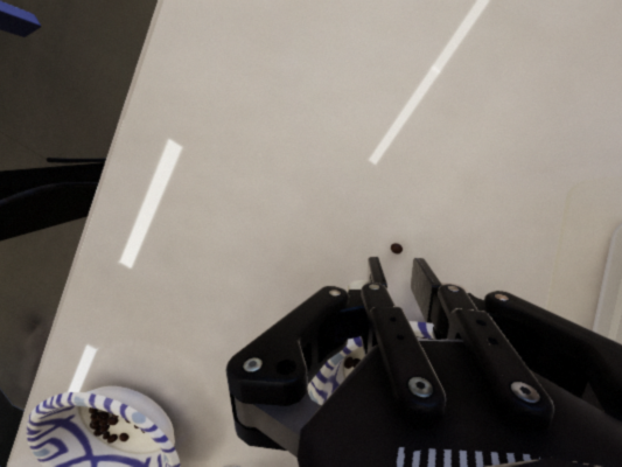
camera depth of pixel x=114, y=396:
0.266 m
camera depth of the patterned bowl at x=60, y=436:
0.291 m
camera depth of pixel x=453, y=123:
0.162 m
